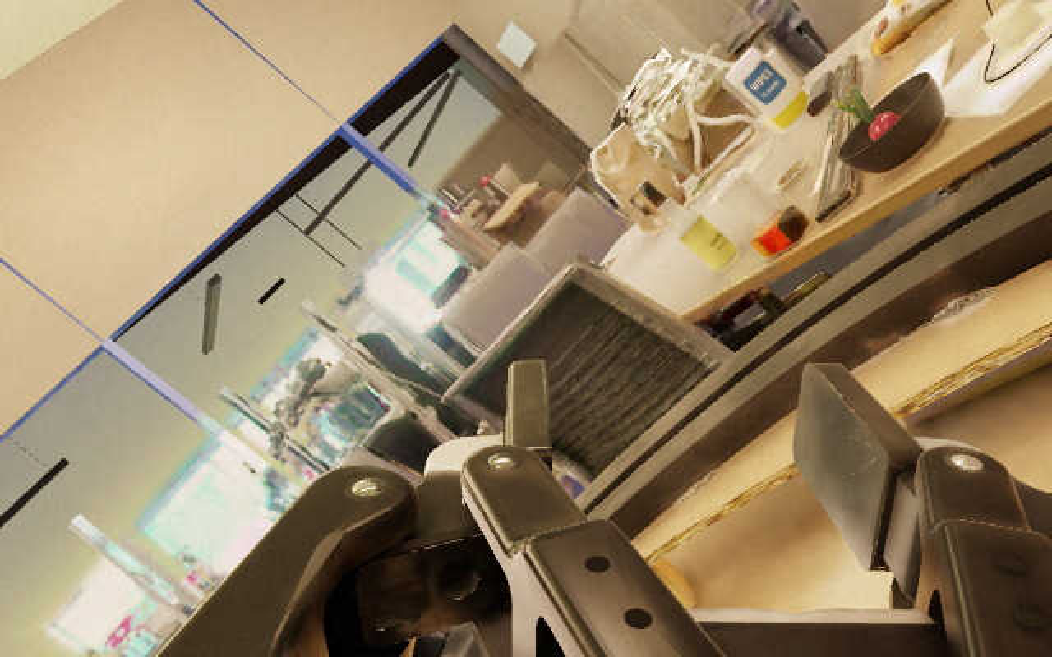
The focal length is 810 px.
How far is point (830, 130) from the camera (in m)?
1.620
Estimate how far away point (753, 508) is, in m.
0.489
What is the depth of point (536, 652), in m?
0.090
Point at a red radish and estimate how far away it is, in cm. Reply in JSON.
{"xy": [855, 99], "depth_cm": 123.7}
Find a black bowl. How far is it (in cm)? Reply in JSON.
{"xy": [922, 120], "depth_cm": 115.7}
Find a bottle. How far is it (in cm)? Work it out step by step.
Location: (679, 220)
Opposite edges: (641, 183), (729, 262)
Size in pixels = sqrt((729 - 641)**2 + (262 - 183)**2) = 118 px
Actual size ~ 23.9 cm
Distance = focal length * actual size / size in pixels = 810 * 23.9 / 118 = 164.1 cm
